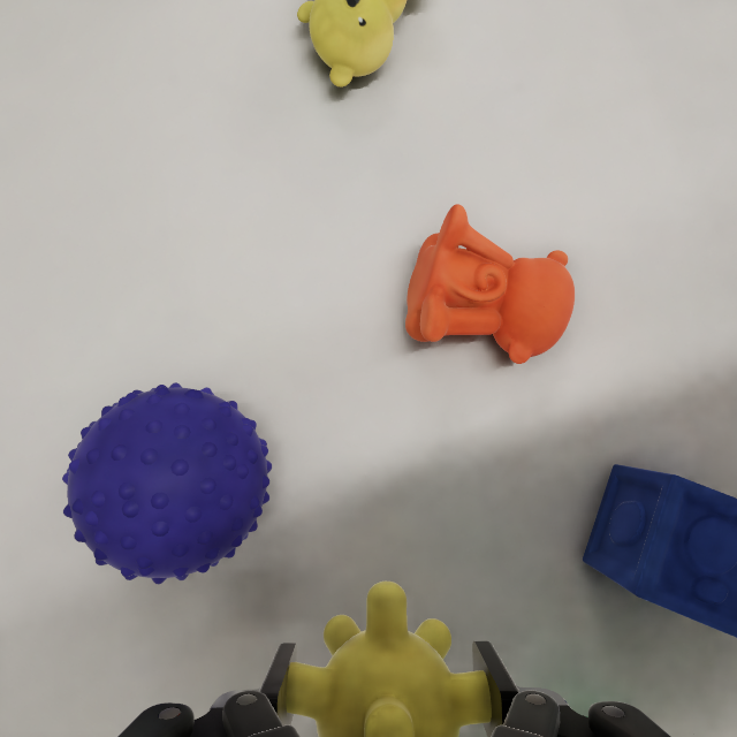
Report the depth value at the blue block located at <635, 526>. Report lengths in mm. 226
Depth of the yellow microbe shaped toy located at <390, 686> from the viewer? Report lengths in mm. 151
Could you check if the purple round toy located at <167, 509> is closer to the camera than 280 millimeters? Reply YES or NO. YES
dist the yellow microbe shaped toy located at <390, 686> to the surface at <450, 295>? Report lengths in mm. 162
I'm checking: the surface at <407, 437> further than 100 millimeters from the camera? Reply YES or NO. YES
What depth would a depth sensor at the camera report for the orange toy located at <483, 271>? Report lengths in mm. 237
From this vantage point, how far off is the surface at <503, 176>? Report lengths in mm. 284
